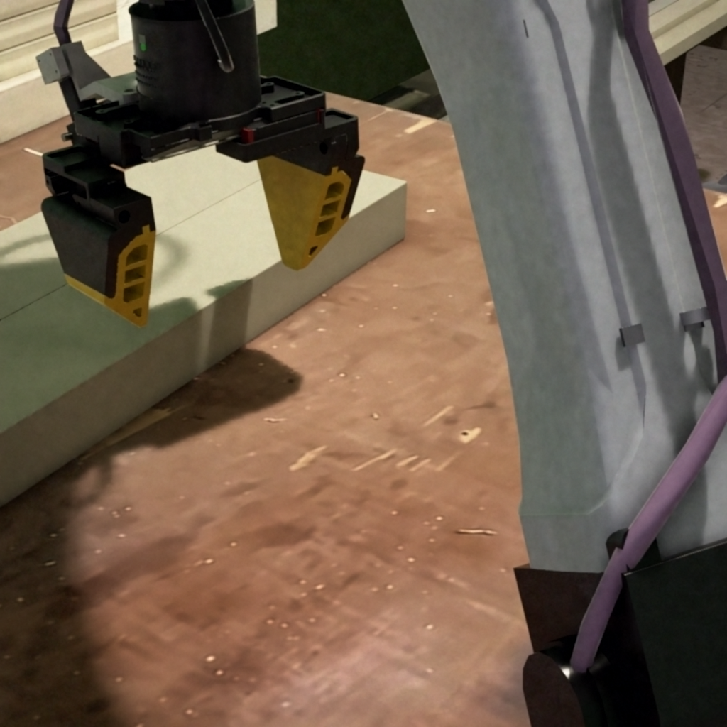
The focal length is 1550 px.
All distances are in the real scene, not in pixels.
[INFO] point-to-point distance the spot at pixel <657, 154>–the spot at pixel <44, 86>: 766 mm.
[INFO] point-to-point distance the spot at pixel <357, 84>–the spot at pixel <610, 348>: 2330 mm.
[INFO] point-to-point distance the spot at pixel <348, 223>–the spot at pixel <575, 515>: 500 mm.
